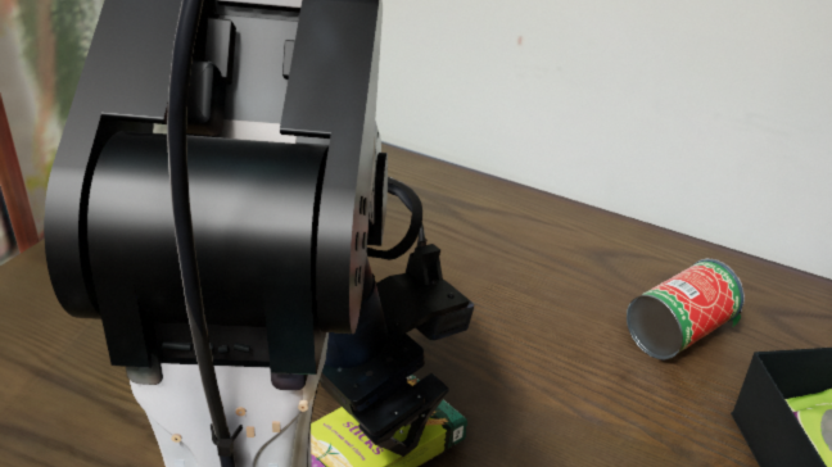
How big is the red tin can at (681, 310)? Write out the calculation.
Physical size ≈ 12.1 cm
Opposite edges: (631, 336), (740, 281)
Size in the image = sqrt((740 - 631)^2 + (336 - 281)^2) = 122 px
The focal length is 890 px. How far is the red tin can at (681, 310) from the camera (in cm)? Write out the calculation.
Depth = focal length * physical size / size in the image = 890 * 12.1 / 122 = 88.3 cm
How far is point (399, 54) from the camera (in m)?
1.14
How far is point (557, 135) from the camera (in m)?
1.10
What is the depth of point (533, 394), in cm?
82.0
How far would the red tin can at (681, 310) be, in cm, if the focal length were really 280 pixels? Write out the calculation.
Depth = focal length * physical size / size in the image = 280 * 12.1 / 122 = 27.8 cm
